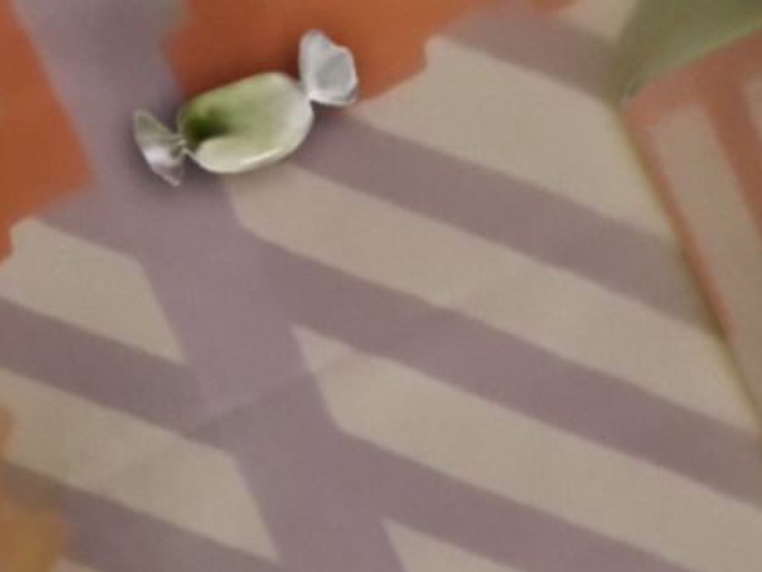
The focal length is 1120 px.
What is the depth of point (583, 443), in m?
0.262
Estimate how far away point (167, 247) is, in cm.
25.5
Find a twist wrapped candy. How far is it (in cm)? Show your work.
Pixel: (249, 129)
Opposite edges: (149, 162), (353, 67)
Size in pixels = √((353 − 149)² + (162 − 67)²) = 225 px
True size ≈ 5.0 cm
Distance from the camera = focal length × true size / size in pixels = 1120 × 5.0 / 225 = 24.9 cm
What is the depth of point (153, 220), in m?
0.255
